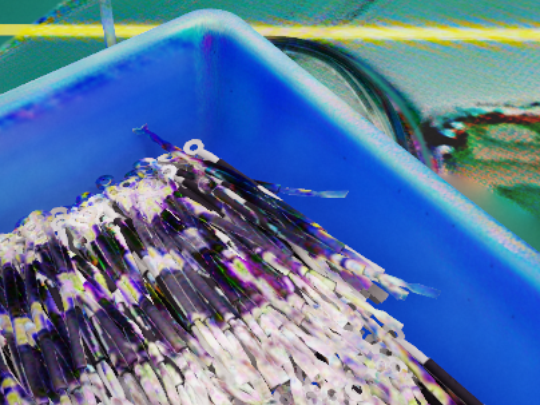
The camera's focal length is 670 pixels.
**Quick one: point x=380, y=177 nearer the lens than point x=31, y=362? Return a boolean.**
false

**What distance separates point x=138, y=292 from point x=380, y=177?**
The distance is about 9.8 centimeters.

**Find the real distance, not the image one, between point x=377, y=118 and point x=519, y=302.**
About 16.3 centimeters.

**What depth does the camera see point x=519, y=302 at?**
I'd estimate 22.7 centimeters.

**For point x=138, y=292 and point x=50, y=190, whose distance to the camera is larger?**
The more distant is point x=50, y=190.

**Which is further into the scene, point x=267, y=104 or point x=377, y=118?**
That's point x=377, y=118.

**What's the 3D distance point x=50, y=190 to point x=267, y=104?**
Roughly 10.0 centimeters in a straight line.

